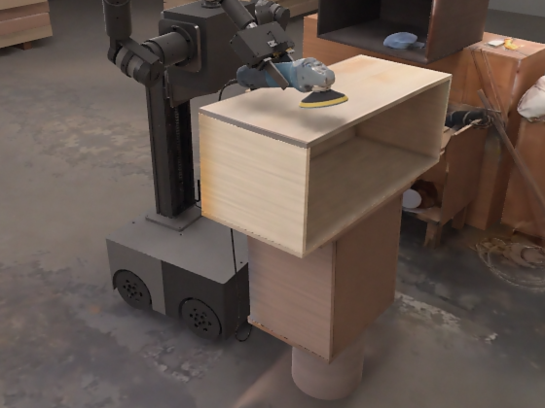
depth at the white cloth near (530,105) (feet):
9.0
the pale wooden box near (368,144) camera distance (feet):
7.1
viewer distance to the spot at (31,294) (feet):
8.7
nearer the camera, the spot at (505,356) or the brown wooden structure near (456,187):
spot at (505,356)
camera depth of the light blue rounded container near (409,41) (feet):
9.0
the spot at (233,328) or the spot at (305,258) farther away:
spot at (233,328)
